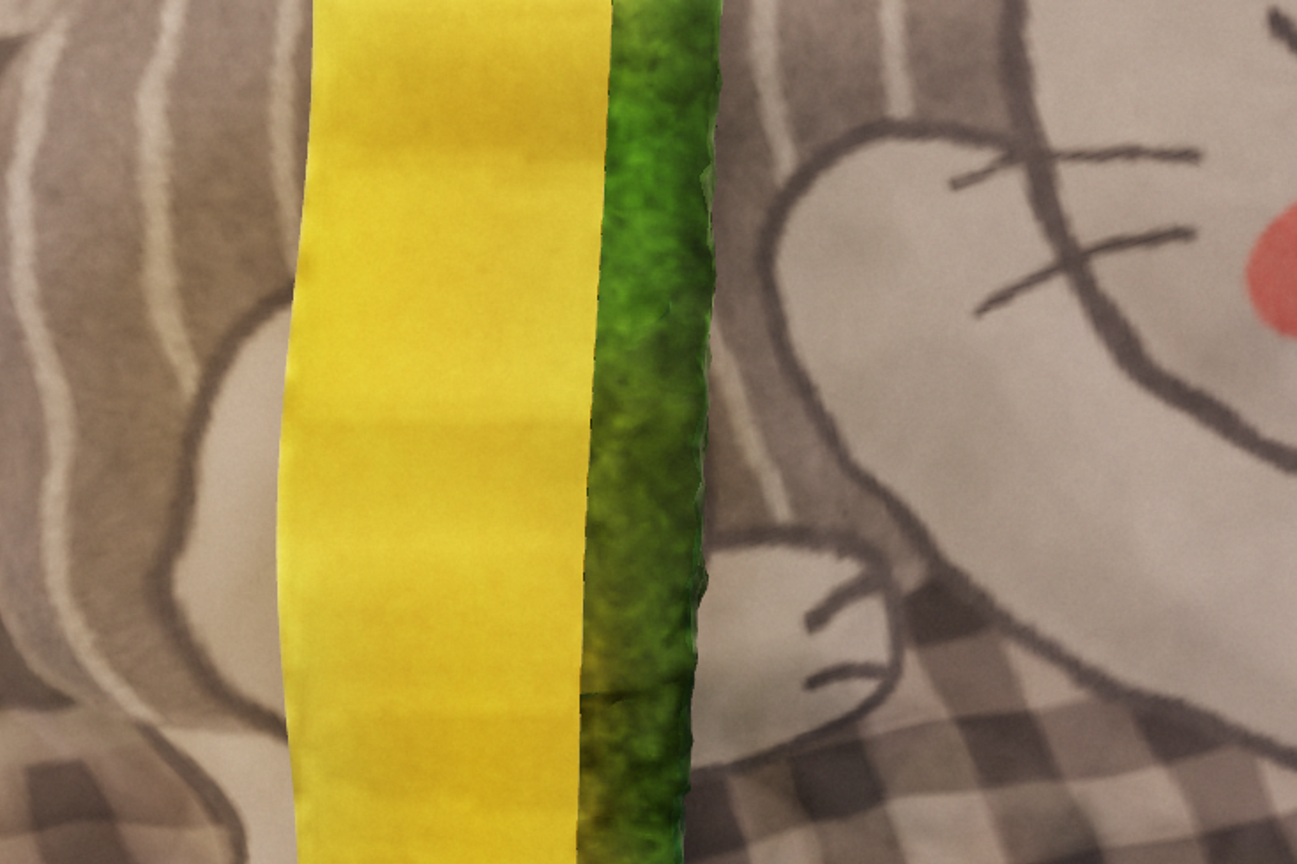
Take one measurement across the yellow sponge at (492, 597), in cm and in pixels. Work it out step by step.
True span ≈ 2.9 cm
Edge pixels: (277, 591), (699, 603)
Span in pixels = √((699 − 277)² + (603 − 591)²) = 422 px
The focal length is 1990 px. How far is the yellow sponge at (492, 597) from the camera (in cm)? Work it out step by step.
Depth = focal length × true span / span in pixels = 1990 × 2.9 / 422 = 13.7 cm
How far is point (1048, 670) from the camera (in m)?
0.214
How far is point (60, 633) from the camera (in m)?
0.218
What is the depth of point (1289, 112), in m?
0.200
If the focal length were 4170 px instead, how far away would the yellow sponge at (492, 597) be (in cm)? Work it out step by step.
Depth = focal length × true span / span in pixels = 4170 × 2.9 / 422 = 28.7 cm
